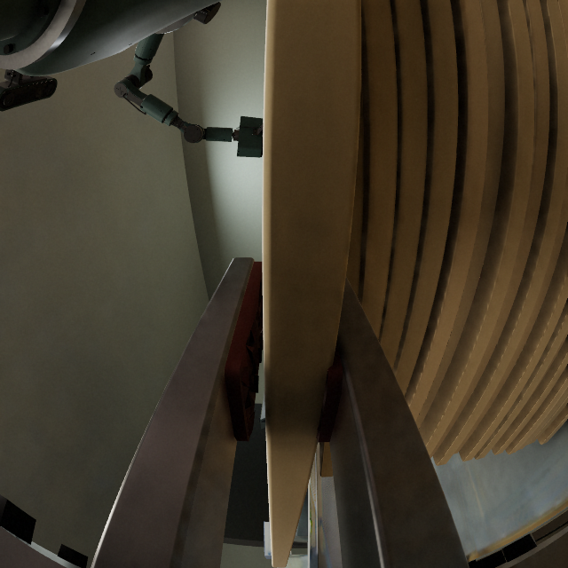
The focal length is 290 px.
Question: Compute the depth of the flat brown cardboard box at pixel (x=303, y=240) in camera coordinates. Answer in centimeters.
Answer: Approximately 2.8 cm.

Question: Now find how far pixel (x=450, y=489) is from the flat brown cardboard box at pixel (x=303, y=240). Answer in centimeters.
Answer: Approximately 44.8 cm.

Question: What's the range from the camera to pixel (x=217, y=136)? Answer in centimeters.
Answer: Approximately 79.5 cm.

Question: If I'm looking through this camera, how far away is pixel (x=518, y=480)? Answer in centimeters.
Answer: Approximately 16.1 cm.

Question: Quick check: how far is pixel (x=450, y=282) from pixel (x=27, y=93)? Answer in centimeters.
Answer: Approximately 64.0 cm.

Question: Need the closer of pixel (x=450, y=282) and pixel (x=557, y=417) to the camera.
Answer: Pixel (x=450, y=282).

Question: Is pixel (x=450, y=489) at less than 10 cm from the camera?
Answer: No.

